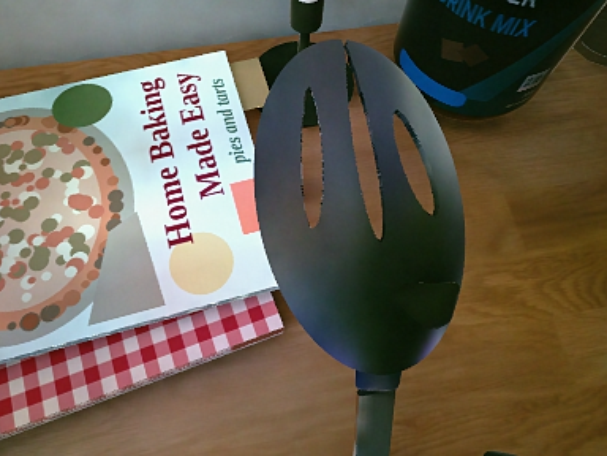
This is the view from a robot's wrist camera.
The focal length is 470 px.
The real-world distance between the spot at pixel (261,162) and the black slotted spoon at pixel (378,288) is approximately 2 in.
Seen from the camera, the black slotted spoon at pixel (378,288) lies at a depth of 5 in.
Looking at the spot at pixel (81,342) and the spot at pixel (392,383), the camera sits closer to the spot at pixel (392,383).
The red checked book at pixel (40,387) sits 12 in from the camera.
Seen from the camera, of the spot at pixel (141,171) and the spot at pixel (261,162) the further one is the spot at pixel (141,171).
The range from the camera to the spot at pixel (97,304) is 12 in.
